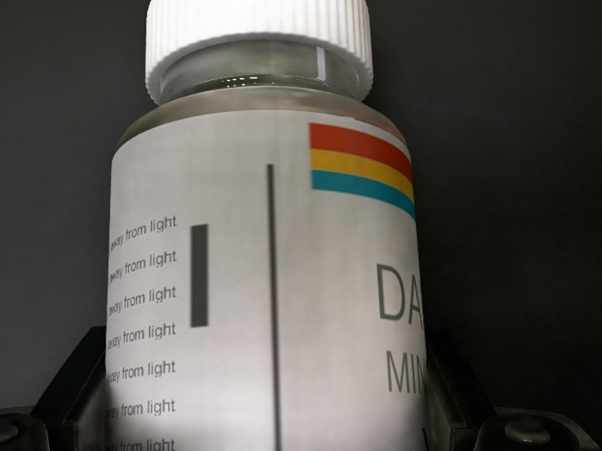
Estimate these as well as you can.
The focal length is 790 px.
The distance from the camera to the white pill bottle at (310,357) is 102mm.
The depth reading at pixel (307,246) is 107mm.
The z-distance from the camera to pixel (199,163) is 110mm.
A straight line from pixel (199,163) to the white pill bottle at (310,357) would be 31mm long.
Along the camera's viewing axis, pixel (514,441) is 91mm out.
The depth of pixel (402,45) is 177mm.
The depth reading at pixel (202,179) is 109mm.
